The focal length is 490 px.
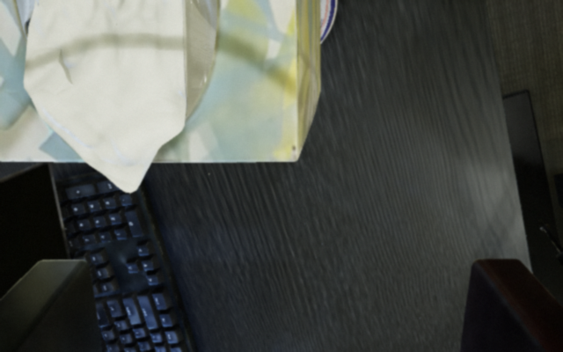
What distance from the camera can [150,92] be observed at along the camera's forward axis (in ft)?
0.523

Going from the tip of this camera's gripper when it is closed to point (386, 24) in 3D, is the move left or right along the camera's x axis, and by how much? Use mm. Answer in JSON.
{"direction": "right", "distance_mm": 99}

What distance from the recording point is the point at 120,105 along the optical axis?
15.7 cm

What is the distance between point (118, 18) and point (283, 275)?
446mm

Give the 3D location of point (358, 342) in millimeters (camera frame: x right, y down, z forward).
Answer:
(91, 198, 580)

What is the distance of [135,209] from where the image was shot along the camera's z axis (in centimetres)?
53.9

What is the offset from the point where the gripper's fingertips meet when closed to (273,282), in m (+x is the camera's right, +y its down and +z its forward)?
(-0.009, 0.105, 0.487)

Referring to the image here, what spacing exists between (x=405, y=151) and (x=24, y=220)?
0.367m

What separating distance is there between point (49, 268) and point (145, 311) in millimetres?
543

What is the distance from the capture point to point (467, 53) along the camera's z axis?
1.490 ft

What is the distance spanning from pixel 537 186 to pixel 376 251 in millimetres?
738

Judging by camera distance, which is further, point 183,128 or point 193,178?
point 193,178

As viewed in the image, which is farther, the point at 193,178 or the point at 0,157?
the point at 193,178

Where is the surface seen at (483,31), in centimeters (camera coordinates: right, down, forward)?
(18.4, -13.2, 44.6)

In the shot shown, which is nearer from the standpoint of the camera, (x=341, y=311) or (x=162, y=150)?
(x=162, y=150)

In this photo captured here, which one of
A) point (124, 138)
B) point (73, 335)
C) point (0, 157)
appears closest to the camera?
point (73, 335)

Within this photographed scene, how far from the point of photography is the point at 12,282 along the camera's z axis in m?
0.430

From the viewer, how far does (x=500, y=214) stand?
0.498 meters

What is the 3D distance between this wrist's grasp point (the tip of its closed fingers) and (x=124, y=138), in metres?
0.091

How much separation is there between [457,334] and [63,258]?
435 millimetres

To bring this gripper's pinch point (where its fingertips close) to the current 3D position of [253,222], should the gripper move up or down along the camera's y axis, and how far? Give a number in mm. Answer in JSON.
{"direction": "down", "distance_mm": 31}

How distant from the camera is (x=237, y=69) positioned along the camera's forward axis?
15.6 centimetres

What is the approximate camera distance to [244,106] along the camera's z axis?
16.0 centimetres

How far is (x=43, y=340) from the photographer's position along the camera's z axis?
63 millimetres

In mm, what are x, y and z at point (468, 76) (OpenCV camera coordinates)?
(176, -94, 461)

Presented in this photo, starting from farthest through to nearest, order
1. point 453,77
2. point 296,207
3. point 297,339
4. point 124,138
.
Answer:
point 297,339 → point 296,207 → point 453,77 → point 124,138

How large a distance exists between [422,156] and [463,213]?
7.5cm
